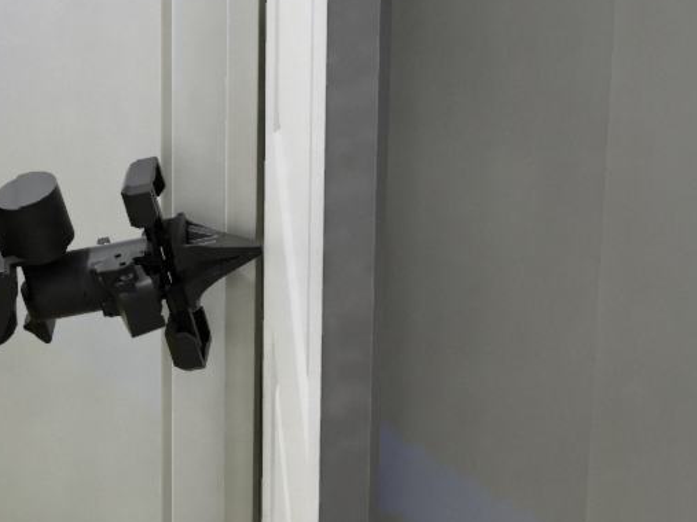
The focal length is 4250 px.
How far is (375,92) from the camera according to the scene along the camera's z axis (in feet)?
9.093

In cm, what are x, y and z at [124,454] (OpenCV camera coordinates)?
(-22.0, 18.9, 417.1)

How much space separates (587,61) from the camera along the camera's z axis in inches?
152.01

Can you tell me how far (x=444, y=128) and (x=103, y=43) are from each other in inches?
12.86

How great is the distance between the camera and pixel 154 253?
3.719 metres

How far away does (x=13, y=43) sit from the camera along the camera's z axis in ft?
13.054

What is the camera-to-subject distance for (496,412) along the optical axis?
407.6 centimetres

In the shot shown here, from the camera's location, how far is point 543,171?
393.1 cm

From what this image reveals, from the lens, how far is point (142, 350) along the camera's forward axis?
13.466ft

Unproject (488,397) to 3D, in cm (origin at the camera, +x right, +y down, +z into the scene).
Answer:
(13.4, 13.1, 407.1)

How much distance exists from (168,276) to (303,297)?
1.972ft

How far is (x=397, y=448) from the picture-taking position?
4131 millimetres

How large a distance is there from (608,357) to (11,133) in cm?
60.3

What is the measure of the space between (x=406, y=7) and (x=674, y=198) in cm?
30.3

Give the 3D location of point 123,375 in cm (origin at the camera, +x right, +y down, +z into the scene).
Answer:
(-21.9, 11.1, 412.6)

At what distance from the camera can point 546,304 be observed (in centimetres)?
400.0
